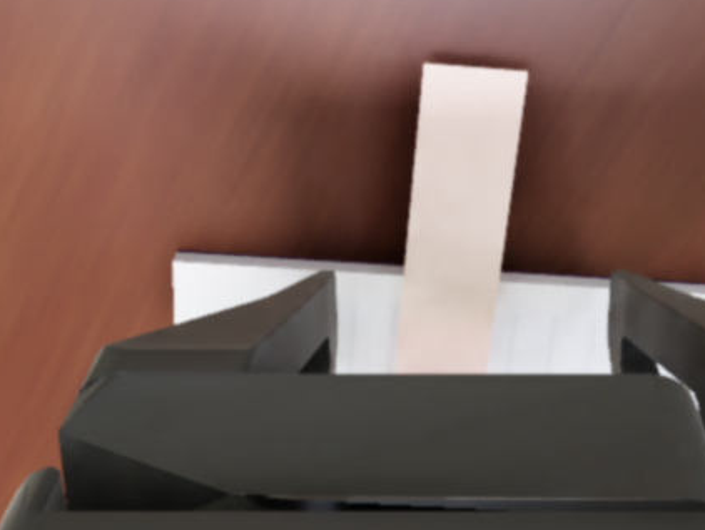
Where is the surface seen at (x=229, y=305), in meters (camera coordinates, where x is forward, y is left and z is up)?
(0.226, 0.024, -0.008)

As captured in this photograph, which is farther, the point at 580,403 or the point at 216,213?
the point at 216,213

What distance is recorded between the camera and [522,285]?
0.221 meters

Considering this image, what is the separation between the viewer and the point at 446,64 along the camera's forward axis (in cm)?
20.4

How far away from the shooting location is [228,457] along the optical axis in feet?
0.405

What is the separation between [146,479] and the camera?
4.86 inches

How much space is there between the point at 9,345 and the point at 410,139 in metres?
0.094

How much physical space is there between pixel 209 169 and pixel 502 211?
0.056 m

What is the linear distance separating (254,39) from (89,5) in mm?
29

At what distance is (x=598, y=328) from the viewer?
22.5 centimetres

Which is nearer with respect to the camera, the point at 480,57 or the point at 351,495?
the point at 351,495

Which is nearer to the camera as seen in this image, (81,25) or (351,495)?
(351,495)

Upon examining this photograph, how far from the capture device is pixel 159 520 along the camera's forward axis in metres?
0.112

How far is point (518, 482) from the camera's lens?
0.115m

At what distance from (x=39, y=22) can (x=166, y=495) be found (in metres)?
0.110

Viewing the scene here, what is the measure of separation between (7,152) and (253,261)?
50mm

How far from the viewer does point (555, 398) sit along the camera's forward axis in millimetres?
126

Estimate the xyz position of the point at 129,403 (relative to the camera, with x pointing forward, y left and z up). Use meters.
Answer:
(0.128, 0.024, -0.015)

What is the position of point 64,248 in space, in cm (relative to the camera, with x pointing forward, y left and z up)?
(22.7, 5.6, 0.3)

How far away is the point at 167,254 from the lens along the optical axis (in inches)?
8.92
